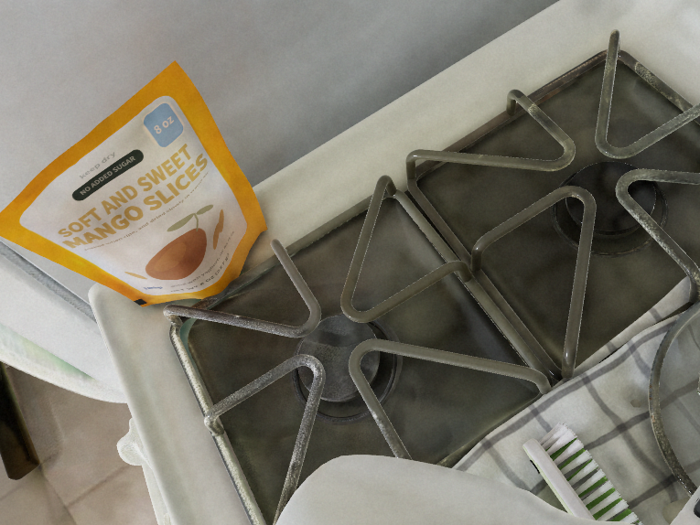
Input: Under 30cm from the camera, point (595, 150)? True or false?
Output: False.
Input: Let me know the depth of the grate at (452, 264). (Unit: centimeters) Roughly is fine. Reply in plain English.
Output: From the lens, the grate at (452, 264) is about 46cm away.
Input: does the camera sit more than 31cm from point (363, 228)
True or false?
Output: True.
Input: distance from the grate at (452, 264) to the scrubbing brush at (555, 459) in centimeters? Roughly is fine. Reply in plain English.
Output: As the crow flies, the grate at (452, 264) to the scrubbing brush at (555, 459) is 15cm.
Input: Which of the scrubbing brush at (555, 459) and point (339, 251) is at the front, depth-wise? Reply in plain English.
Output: Between the scrubbing brush at (555, 459) and point (339, 251), the one that comes first in depth is the scrubbing brush at (555, 459).
